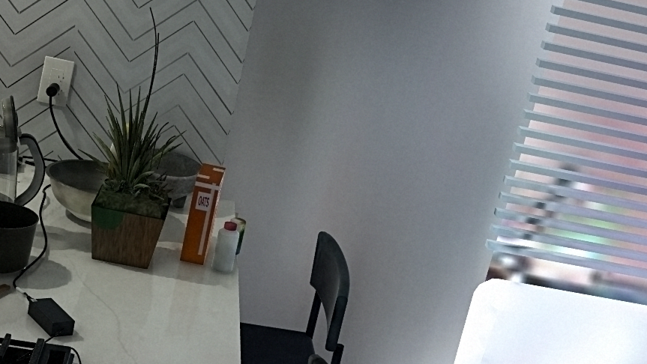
In camera coordinates, the orange carton @ (x=214, y=179) has a depth of 273 cm.
The camera's distance to the dark pot @ (x=0, y=247) comes out to 243 cm.
The potted plant @ (x=127, y=222) lies at roughly 261 cm from the camera.
Measured from the camera, the closer of the surface at (x=176, y=93) and the surface at (x=136, y=317) is the surface at (x=136, y=317).
The surface at (x=237, y=67) has a depth from the camera of 317 cm.
